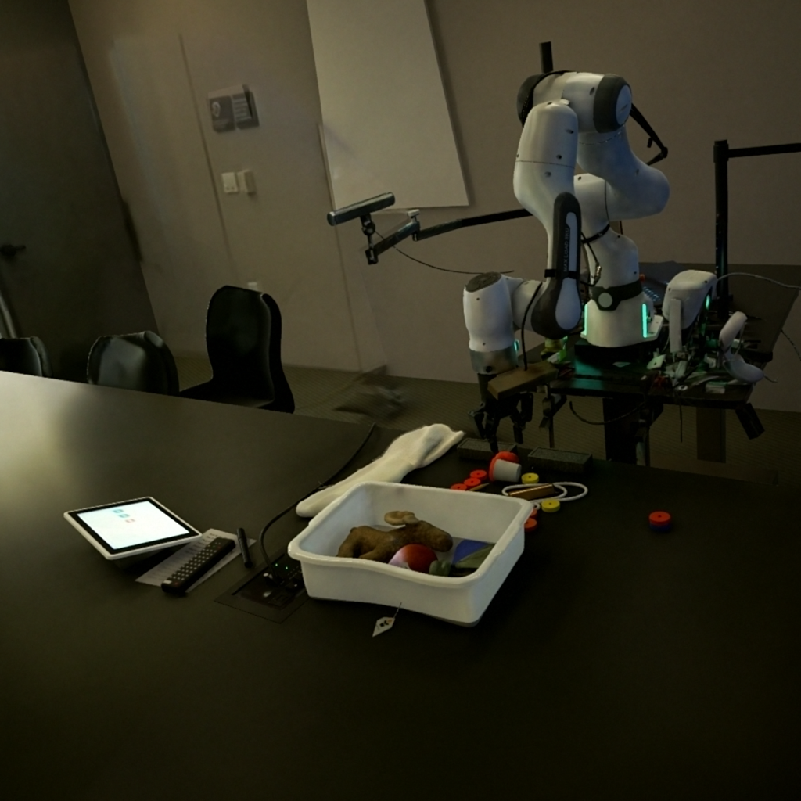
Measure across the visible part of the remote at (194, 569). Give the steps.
Physical size ~ 16.5 cm
Edges: (167, 592), (231, 539)
Apparent size = sqrt((231 - 167)**2 + (592 - 539)**2) = 83 px
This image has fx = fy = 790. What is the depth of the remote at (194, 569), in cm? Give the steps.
Distance from the camera = focal length * physical size / apparent size = 790 * 16.5 / 83 = 157.0 cm
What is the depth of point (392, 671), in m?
1.160
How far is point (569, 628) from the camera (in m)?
1.189
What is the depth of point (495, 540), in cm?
141.2
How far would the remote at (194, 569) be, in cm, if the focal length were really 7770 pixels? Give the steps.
Distance from the camera = focal length * physical size / apparent size = 7770 * 16.5 / 83 = 1544.6 cm
